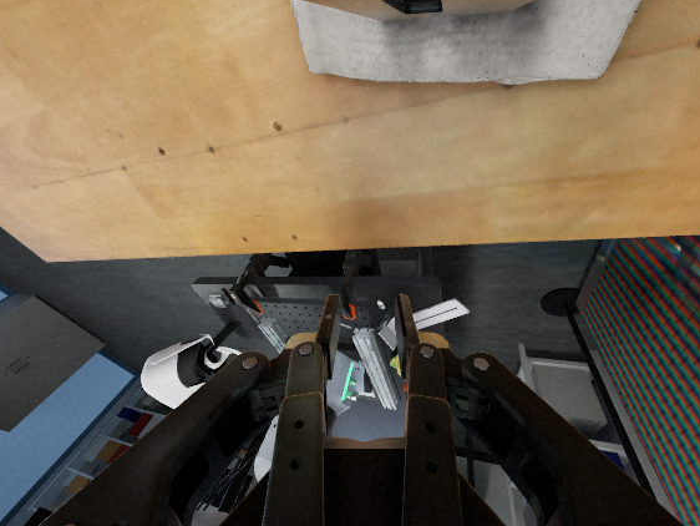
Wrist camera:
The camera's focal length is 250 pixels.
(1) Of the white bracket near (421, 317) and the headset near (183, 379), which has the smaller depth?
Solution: I'd say the white bracket.
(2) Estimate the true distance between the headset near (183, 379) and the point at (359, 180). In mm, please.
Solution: Somewhere around 573 mm.
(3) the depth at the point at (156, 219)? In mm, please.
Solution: I'd estimate 392 mm.
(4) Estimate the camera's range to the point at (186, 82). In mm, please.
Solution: I'd estimate 241 mm.
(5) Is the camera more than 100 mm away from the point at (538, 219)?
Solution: Yep
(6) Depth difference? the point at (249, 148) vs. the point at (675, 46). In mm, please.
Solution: The gap is 134 mm.
